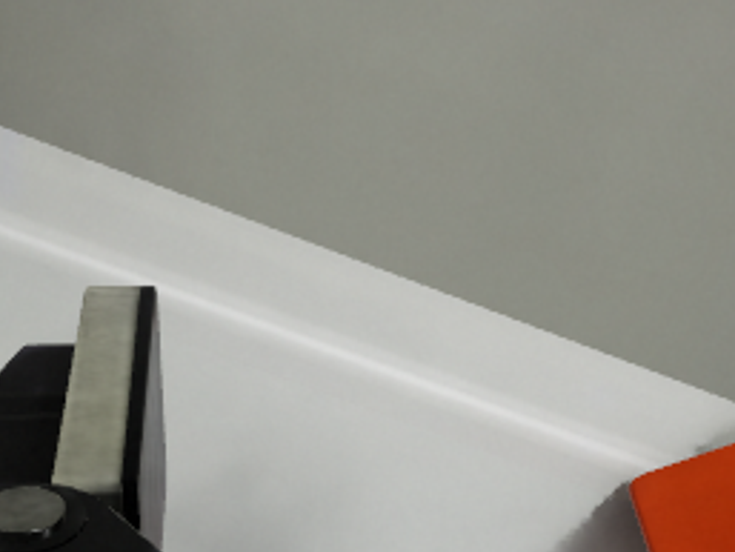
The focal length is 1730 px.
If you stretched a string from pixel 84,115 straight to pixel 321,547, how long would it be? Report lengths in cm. 20.6
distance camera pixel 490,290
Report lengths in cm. 49.3
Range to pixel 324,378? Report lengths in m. 0.273
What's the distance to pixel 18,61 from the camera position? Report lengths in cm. 45.2
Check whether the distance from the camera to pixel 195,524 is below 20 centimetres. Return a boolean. False
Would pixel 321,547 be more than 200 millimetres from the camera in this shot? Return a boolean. True
